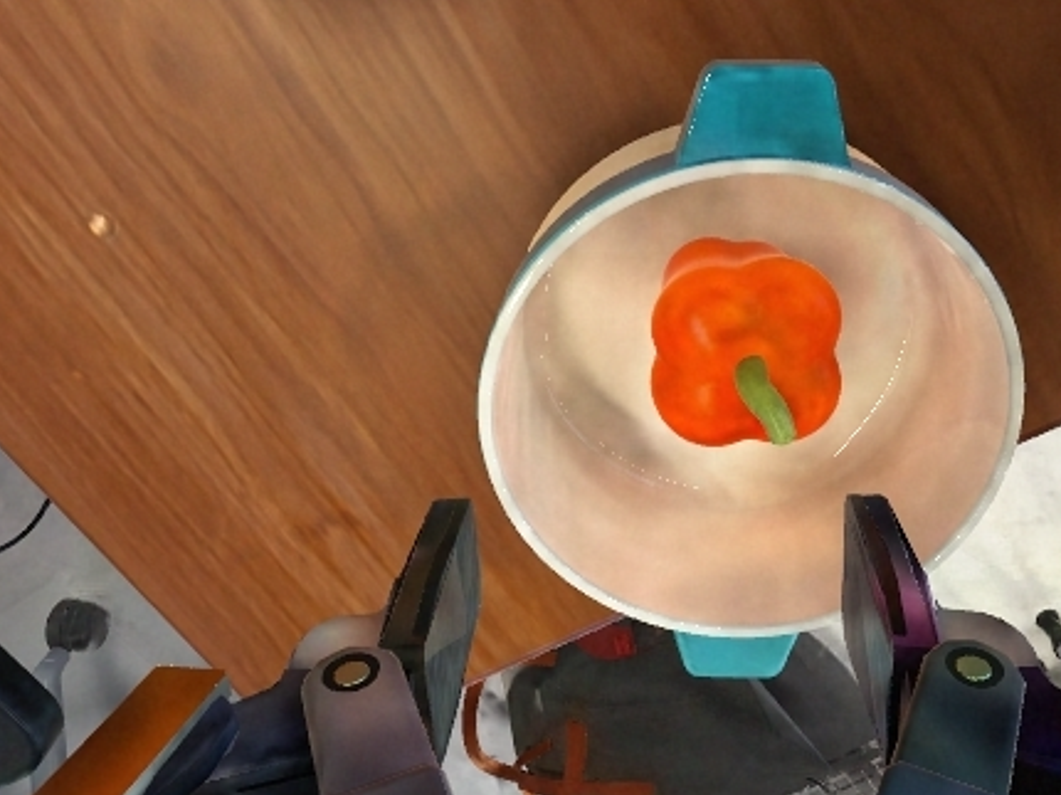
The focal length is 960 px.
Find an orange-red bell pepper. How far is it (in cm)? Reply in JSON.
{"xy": [771, 369], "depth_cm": 21.7}
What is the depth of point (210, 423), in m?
0.287
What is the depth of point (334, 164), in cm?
25.5
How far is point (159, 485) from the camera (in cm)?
29.6
